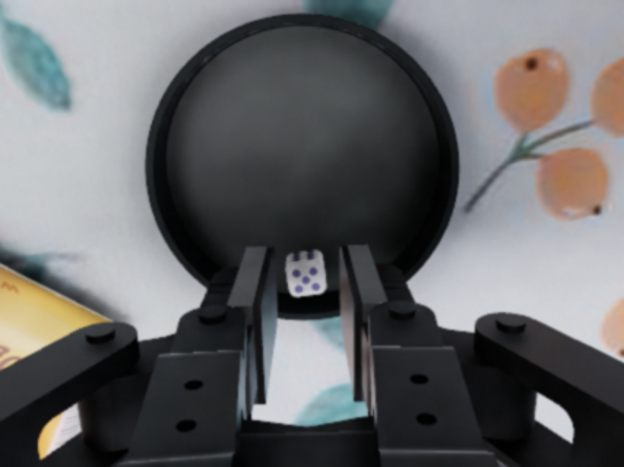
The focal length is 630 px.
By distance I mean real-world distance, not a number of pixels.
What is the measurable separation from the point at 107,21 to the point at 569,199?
0.141 metres

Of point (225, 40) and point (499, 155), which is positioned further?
point (499, 155)

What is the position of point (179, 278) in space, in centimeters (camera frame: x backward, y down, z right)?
(-19.5, 1.4, -4.1)

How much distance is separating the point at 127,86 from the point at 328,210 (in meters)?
0.066

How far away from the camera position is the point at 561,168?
18.5 cm

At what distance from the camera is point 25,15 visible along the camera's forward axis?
0.170 metres

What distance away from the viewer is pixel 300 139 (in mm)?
178

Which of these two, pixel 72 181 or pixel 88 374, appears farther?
pixel 72 181

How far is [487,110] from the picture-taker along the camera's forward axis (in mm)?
180

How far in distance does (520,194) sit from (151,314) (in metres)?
0.119

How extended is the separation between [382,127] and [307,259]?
0.043 m

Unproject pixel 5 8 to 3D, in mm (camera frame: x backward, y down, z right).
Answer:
(-170, -60, -81)

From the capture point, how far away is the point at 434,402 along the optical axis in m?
0.080

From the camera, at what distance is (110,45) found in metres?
0.173

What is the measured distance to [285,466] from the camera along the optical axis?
78 millimetres

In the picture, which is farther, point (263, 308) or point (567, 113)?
point (567, 113)

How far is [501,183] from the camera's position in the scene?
0.187 m
